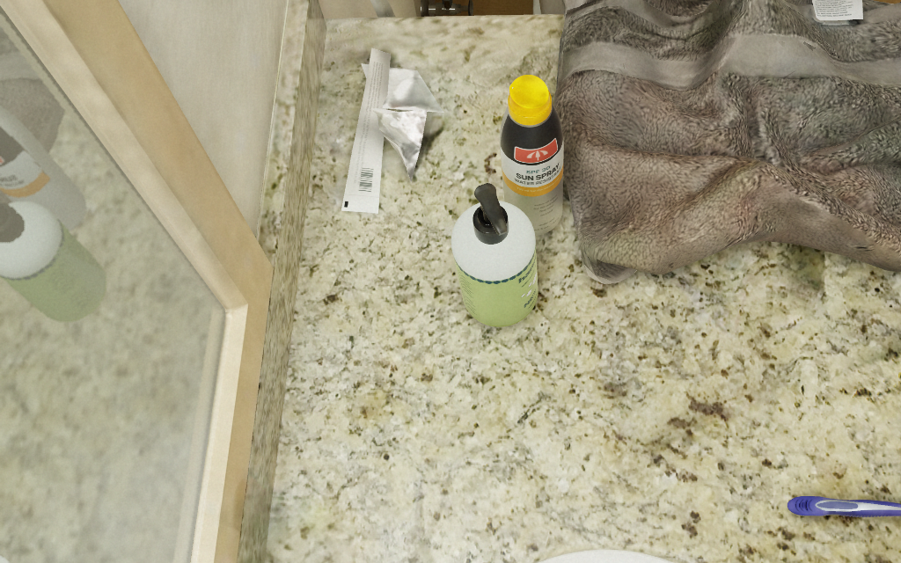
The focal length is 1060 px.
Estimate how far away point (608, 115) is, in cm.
97.7
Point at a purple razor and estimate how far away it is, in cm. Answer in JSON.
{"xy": [805, 508], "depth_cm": 83.3}
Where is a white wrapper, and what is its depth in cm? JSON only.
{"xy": [367, 183], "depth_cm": 99.3}
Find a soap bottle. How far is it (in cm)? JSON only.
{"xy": [484, 268], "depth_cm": 82.2}
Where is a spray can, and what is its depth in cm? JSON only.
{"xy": [534, 126], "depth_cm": 81.0}
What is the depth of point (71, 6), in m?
0.514
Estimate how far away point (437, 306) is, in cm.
94.2
